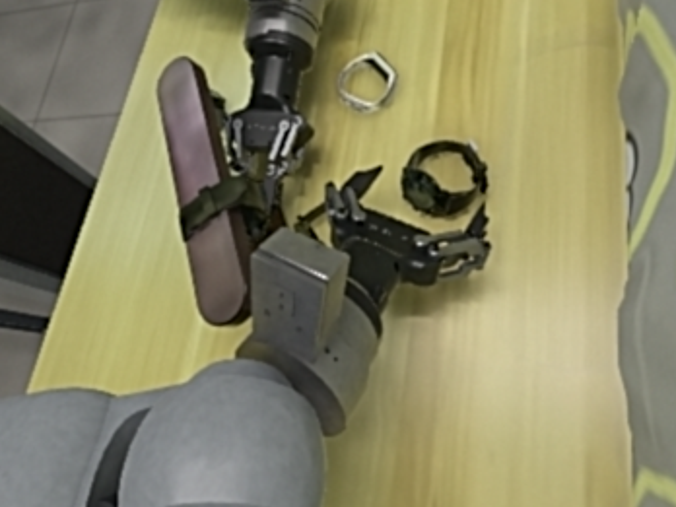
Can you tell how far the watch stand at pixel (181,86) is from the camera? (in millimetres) 386
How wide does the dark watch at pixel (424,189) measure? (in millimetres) 83
